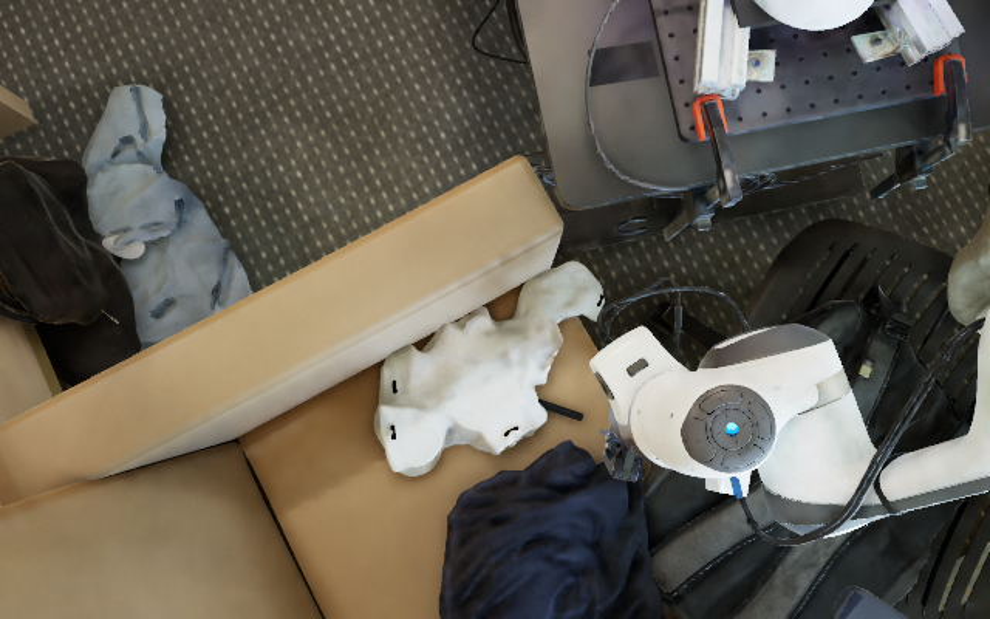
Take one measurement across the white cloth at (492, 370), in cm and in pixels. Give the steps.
Physical span ≈ 17.9 cm
Edge pixels: (464, 315), (527, 436)
Span in pixels = √((527 − 464)² + (436 − 315)²) = 136 px
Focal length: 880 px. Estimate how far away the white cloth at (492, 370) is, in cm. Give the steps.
Depth = focal length × physical span ÷ span in pixels = 880 × 17.9 ÷ 136 = 115.8 cm
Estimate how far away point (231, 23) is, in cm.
165.5
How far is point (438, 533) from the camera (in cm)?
115.6
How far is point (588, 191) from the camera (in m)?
0.92
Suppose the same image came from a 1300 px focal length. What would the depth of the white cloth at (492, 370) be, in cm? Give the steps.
Depth = focal length × physical span ÷ span in pixels = 1300 × 17.9 ÷ 136 = 171.1 cm
